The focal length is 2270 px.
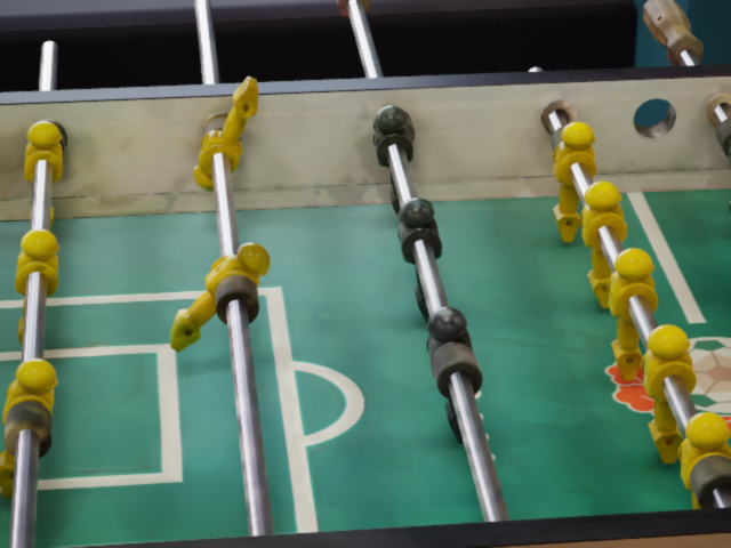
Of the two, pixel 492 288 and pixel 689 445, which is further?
pixel 492 288

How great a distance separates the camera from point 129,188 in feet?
6.556

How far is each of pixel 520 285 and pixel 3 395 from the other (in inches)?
17.40

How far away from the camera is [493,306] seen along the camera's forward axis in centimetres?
185.6

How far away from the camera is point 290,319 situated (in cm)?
183.8

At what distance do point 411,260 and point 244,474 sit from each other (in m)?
0.352

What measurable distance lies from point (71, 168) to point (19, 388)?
46.4 cm

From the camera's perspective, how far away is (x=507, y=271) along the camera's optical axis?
6.274 feet

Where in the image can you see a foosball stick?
(238, 306)

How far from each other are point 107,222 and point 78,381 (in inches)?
11.06

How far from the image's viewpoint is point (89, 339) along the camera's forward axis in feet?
5.933

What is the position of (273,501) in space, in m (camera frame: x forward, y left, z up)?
(1.598, 0.065, -0.161)

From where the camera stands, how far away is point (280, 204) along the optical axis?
79.39 inches

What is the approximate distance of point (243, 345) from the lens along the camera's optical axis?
1.628 metres

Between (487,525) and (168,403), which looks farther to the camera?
(168,403)

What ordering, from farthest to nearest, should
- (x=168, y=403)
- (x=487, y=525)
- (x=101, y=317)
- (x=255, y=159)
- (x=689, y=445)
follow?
(x=255, y=159) > (x=101, y=317) > (x=168, y=403) > (x=689, y=445) > (x=487, y=525)

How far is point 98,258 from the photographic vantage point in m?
1.935

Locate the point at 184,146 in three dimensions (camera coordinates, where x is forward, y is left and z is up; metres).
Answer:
(1.985, 0.158, 0.111)
